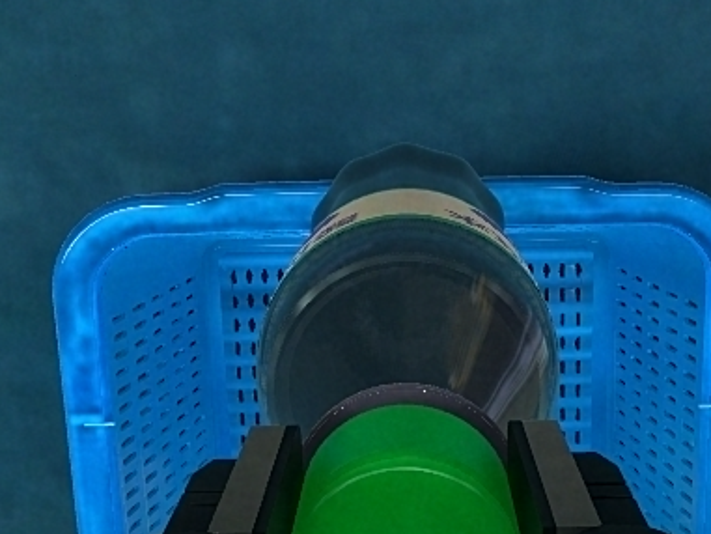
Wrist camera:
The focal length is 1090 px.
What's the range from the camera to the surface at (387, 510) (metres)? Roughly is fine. Approx. 0.14 m.
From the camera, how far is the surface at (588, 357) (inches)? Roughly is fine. Approx. 21 in.
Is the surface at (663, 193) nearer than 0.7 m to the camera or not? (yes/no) Yes.
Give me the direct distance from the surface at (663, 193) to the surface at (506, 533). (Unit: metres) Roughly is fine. Approx. 0.29 m.
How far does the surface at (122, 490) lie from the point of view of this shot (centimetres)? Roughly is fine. Approx. 45 cm.
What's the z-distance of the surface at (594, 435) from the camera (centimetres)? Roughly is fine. Approx. 53 cm.
